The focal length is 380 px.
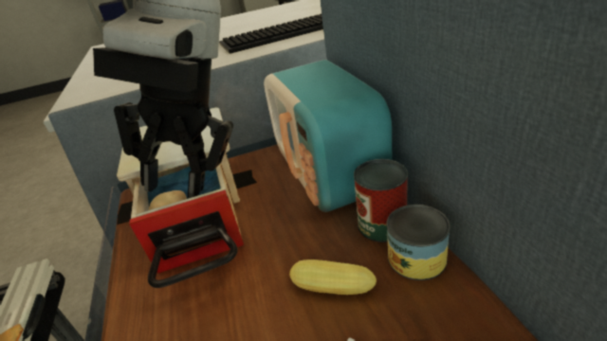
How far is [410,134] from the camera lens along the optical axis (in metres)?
0.446

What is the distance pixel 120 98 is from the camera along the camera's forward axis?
62.8cm

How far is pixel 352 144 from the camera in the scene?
0.452 metres

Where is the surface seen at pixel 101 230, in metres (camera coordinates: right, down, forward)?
(-0.893, 0.265, 1.657)

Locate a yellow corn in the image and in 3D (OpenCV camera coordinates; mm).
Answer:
[316,271], at (13, 106, 393)

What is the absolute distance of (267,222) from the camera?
518 mm

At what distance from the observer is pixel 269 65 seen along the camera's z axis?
698 mm

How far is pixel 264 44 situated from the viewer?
106.8 centimetres

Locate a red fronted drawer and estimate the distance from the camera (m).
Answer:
(208, 226), 0.450 m

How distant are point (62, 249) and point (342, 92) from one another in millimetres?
1602

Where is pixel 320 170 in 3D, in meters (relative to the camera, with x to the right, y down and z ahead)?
(0.020, 0.001, 0.457)

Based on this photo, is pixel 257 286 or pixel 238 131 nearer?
pixel 257 286

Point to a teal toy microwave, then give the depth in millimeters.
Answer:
(313,104), 458 millimeters

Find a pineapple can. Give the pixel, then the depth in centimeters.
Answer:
[412,241], 38.2 centimeters

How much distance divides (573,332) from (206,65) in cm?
41.4

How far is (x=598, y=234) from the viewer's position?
0.812 feet

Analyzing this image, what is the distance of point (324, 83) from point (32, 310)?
0.448m

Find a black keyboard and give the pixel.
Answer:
[288,28]

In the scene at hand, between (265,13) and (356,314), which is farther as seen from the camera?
(265,13)

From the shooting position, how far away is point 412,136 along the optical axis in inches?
17.46

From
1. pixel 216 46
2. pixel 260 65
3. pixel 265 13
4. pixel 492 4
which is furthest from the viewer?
pixel 265 13

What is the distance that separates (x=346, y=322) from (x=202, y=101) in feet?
0.917
